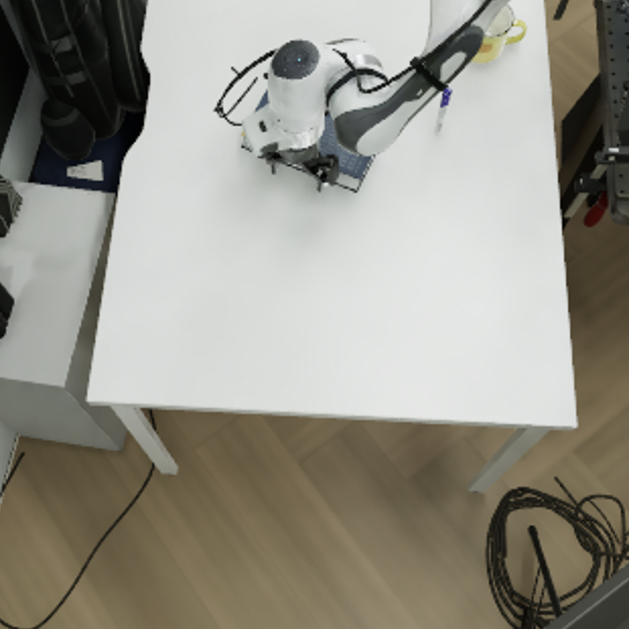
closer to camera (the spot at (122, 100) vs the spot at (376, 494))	spot at (122, 100)
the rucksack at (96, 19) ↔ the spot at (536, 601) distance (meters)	1.57
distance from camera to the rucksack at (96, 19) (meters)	1.63
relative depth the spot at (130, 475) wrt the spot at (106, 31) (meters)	0.43
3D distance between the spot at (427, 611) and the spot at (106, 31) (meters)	1.44
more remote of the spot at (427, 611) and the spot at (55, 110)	spot at (427, 611)
